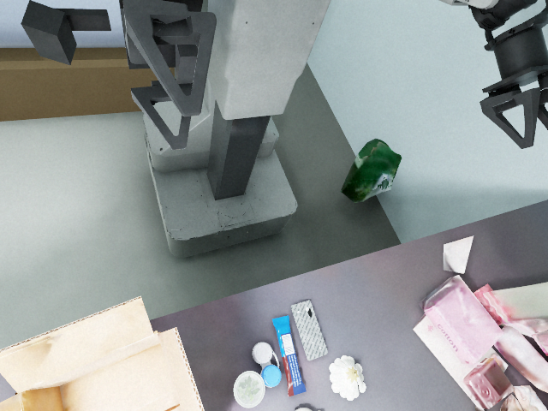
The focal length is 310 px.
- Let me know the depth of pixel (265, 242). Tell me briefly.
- Maybe 1.38 metres.
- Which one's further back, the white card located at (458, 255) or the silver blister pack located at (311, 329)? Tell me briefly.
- That's the white card.
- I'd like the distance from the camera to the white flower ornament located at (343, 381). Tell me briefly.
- Maybe 0.48 metres.
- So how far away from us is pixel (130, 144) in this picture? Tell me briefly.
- About 1.44 metres from the camera.
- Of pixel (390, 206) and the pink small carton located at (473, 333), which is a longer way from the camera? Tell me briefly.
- I'd go with pixel (390, 206).
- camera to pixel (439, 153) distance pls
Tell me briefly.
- 1.26 metres.
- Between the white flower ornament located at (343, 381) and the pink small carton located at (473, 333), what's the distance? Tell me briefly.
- The distance is about 0.26 metres.
